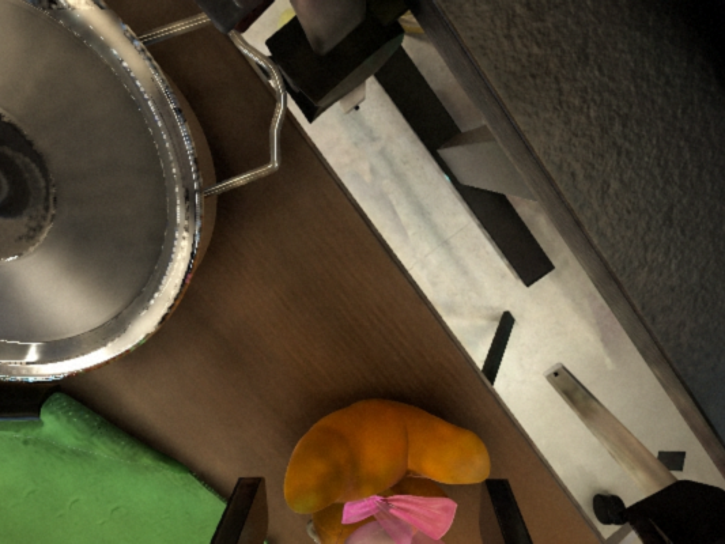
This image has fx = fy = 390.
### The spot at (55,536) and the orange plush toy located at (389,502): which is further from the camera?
The spot at (55,536) sits farther back.

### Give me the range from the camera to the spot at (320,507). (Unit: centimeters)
Maybe 10 centimeters.

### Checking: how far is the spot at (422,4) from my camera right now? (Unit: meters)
0.08 meters.

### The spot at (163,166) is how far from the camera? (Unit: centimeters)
It's about 9 centimeters away.

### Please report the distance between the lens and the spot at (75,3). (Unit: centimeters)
Somewhere near 8 centimeters.

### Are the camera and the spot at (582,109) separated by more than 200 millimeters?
No

